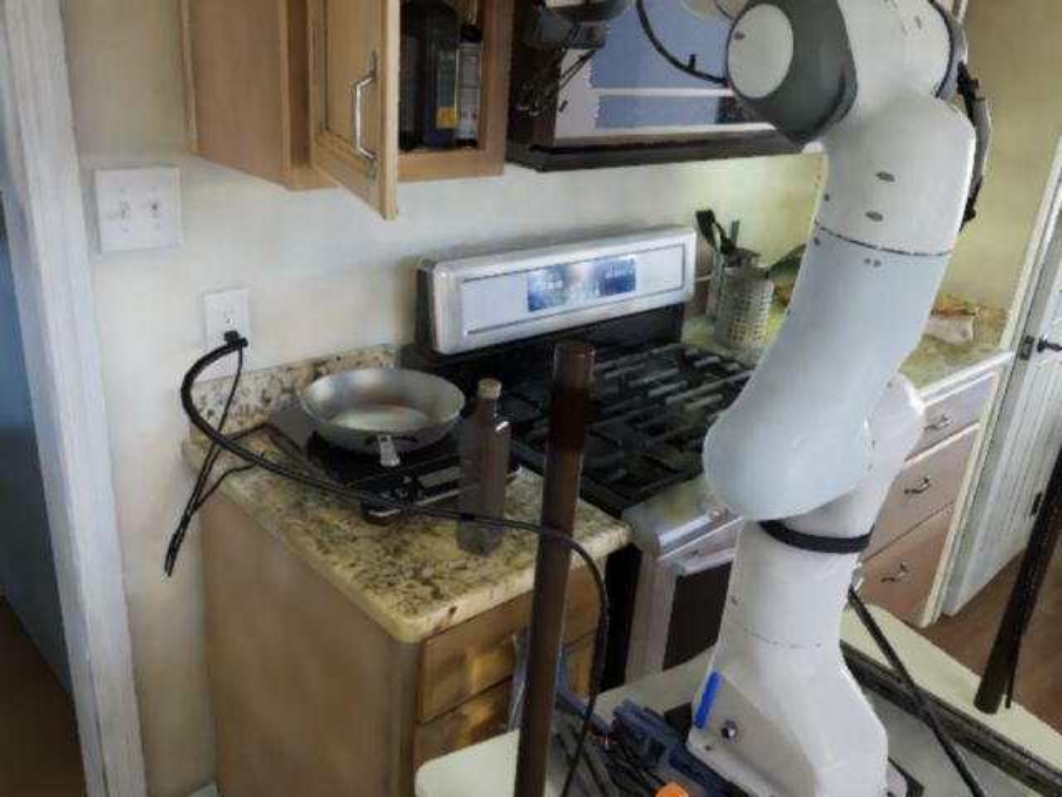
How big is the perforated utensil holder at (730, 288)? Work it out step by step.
Actual size ~ 21.7 cm
Opposite edges: (736, 350), (751, 267)
Size in the image = sqrt((751 - 736)**2 + (350 - 267)**2) = 84 px
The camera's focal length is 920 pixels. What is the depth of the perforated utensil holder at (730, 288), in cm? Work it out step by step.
Distance from the camera = focal length * actual size / size in the image = 920 * 21.7 / 84 = 237.7 cm
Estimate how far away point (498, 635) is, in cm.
131.5
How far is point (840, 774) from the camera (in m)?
0.844
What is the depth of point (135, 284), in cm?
144.8
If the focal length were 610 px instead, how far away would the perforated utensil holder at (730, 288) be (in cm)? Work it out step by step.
Distance from the camera = focal length * actual size / size in the image = 610 * 21.7 / 84 = 157.6 cm
